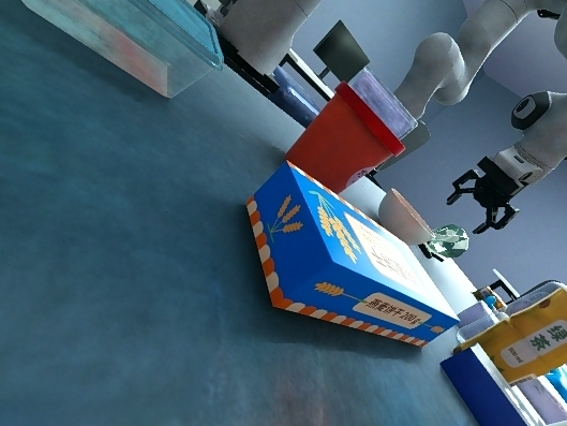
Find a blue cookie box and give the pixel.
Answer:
(331, 282)

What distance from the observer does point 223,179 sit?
9.95 inches

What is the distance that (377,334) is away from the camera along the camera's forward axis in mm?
268

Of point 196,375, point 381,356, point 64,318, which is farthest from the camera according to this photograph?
point 381,356

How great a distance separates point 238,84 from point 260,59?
159 millimetres

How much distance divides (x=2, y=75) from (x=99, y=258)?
10.8cm

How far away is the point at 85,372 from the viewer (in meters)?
0.100

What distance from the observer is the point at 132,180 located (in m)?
0.174

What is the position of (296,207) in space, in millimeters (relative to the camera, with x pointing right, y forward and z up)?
(9, 209, 4)

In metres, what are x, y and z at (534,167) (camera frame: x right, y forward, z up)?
(0.497, 0.625, 0.089)

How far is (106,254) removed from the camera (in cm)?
13.3

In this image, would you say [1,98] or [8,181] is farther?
[1,98]

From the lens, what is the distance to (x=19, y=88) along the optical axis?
0.158 metres

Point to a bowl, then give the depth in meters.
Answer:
(392, 218), 0.560 meters

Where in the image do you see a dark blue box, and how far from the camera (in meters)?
(480, 385), 0.305 meters

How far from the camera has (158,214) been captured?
171 millimetres

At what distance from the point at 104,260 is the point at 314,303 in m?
0.120

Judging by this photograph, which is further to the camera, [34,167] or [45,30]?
[45,30]

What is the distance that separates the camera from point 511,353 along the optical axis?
0.344 m

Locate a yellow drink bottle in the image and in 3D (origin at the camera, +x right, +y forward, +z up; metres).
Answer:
[531,350], at (0.259, 0.335, -0.143)

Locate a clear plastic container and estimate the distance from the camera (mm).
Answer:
[114, 26], 222 mm

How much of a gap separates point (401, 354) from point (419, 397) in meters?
0.035
